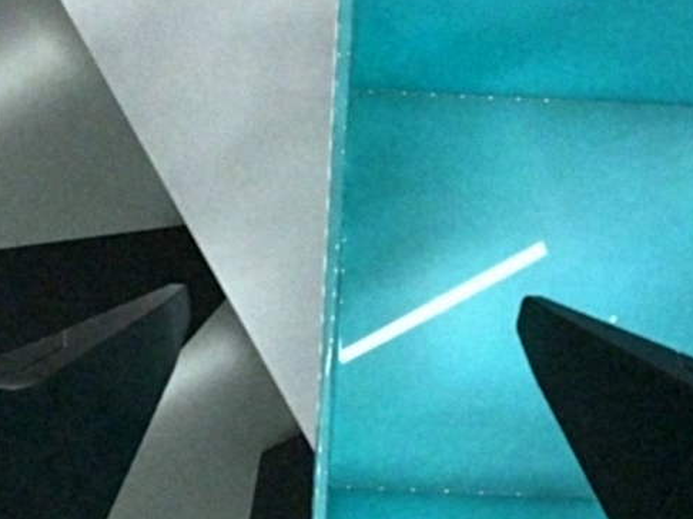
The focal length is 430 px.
Compared with the spot at (x=593, y=385), is the spot at (x=603, y=203) farther from the camera?
Answer:
yes
Compute the depth of the spot at (x=248, y=19) in camera coordinates. I need it in m. Roughly is fine. Digits only.
Answer:
0.20
depth from camera for the spot at (x=652, y=36)
I need it in m. Roughly is fine. Digits only.
Answer:
0.16
Please identify which of the spot at (x=448, y=253) and the spot at (x=133, y=146) is nearest the camera.
Answer:
spot at (x=448, y=253)
Checking: how far is the spot at (x=66, y=43) from my camera right now (m)? Roughly is fine. Digits only.
Answer:
0.77
